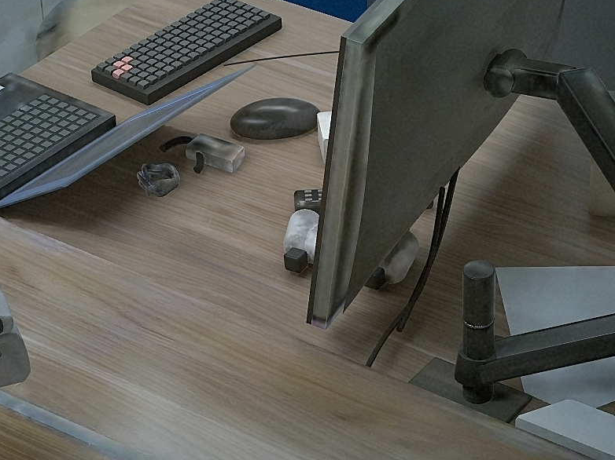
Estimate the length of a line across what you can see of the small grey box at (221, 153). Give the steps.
Actual size ≈ 7.6 cm
Endpoints: (188, 143), (242, 160)
Size in pixels = √((242 - 188)² + (160 - 143)²) = 57 px
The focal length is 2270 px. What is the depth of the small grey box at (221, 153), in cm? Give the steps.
Distance from the camera = focal length · actual size / size in pixels = 2270 · 7.6 / 57 = 302.7 cm
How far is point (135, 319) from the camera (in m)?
2.587
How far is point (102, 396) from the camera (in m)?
2.474
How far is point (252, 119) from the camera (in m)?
2.990
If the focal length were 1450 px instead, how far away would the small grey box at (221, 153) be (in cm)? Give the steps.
Distance from the camera = focal length · actual size / size in pixels = 1450 · 7.6 / 57 = 193.3 cm
